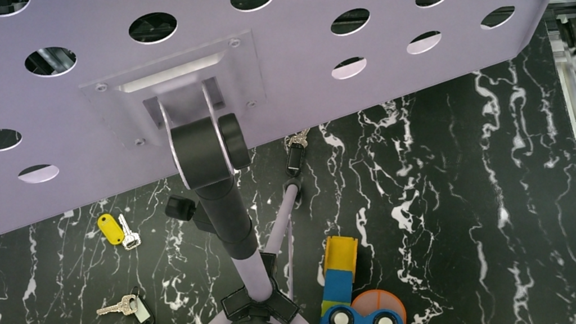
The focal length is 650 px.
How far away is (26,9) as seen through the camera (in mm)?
233

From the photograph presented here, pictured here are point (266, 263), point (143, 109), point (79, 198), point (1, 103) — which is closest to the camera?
point (1, 103)

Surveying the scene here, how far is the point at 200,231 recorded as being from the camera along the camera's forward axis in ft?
2.789

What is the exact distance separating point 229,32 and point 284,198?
1.633ft

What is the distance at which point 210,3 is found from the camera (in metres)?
0.264

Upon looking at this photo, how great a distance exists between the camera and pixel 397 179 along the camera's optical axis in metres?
0.860

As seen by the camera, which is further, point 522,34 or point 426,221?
point 426,221

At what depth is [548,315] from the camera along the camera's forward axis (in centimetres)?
77.0

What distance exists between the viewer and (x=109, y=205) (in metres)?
0.876

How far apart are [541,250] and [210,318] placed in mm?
417

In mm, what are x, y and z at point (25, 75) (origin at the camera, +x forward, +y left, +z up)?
(265, 107, 35)

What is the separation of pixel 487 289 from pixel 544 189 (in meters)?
0.156

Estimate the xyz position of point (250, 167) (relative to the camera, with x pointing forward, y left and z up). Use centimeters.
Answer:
(88.4, 5.1, -0.8)

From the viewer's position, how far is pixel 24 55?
254mm

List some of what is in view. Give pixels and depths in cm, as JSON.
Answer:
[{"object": "pale music stand", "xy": [275, 55], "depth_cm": 31.5}, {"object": "colorful toy vehicle", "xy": [339, 306], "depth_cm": 73.5}]

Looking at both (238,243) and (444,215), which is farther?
(444,215)

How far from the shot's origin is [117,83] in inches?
11.42

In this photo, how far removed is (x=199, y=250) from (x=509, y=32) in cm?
55.4
